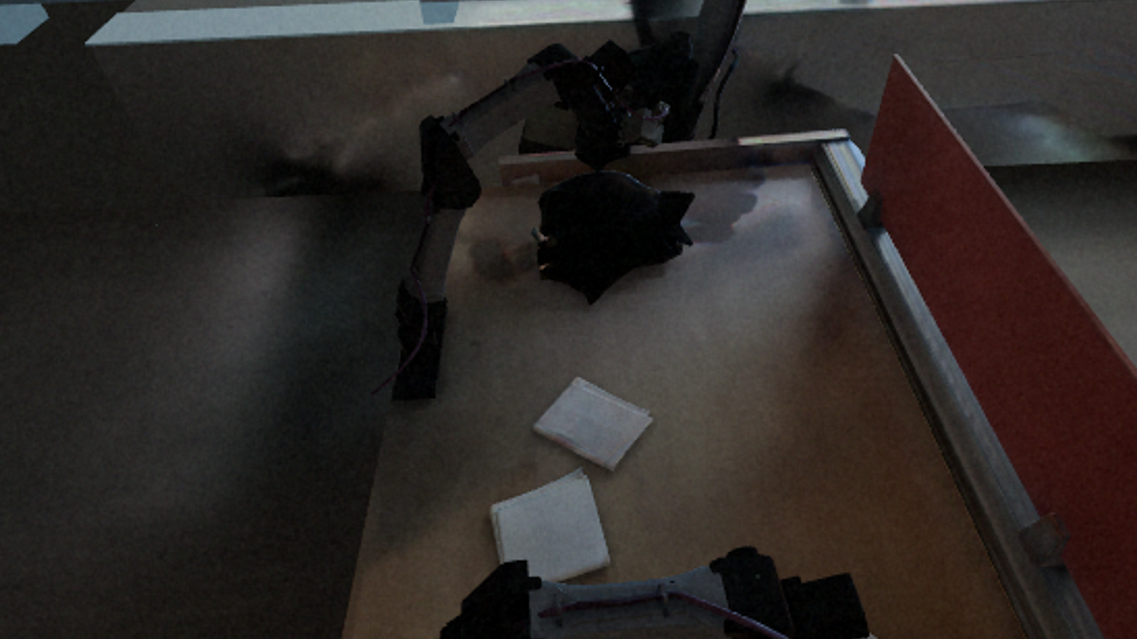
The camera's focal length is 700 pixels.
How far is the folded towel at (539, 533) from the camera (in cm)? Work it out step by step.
Physical size ≈ 15.5 cm
Opposite edges: (496, 547), (597, 515)
Size in the image = √((597 − 496)² + (547 − 515)²) = 106 px
Depth = focal length × physical size ÷ size in the image = 700 × 15.5 ÷ 106 = 102.4 cm
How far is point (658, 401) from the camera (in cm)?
122.6
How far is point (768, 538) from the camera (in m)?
1.044
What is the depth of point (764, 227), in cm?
154.8
